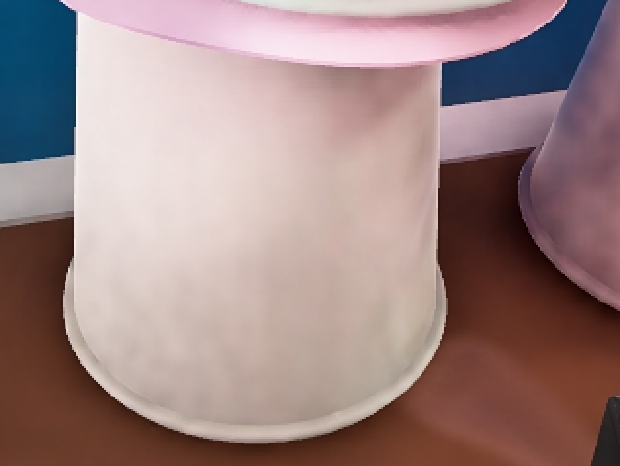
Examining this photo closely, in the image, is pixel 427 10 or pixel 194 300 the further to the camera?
pixel 194 300

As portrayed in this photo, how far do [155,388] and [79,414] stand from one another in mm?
15

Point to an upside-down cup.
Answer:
(231,175)

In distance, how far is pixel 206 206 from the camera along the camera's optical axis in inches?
4.97

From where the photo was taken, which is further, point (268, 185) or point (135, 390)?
point (135, 390)

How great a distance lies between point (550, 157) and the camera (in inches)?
7.38

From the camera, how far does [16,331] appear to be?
0.543 ft

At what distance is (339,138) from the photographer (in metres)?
0.123

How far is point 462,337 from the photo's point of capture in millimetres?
170

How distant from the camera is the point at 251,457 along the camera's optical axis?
0.148m

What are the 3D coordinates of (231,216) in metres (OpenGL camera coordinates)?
(-0.011, 0.002, -0.127)

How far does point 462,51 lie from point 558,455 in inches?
2.98

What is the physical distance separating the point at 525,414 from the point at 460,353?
1.6 cm

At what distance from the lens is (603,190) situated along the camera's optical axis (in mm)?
171

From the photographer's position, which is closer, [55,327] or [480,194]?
[55,327]

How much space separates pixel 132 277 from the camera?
13.9cm

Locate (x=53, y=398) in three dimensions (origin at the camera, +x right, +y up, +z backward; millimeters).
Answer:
(-43, -28, -155)
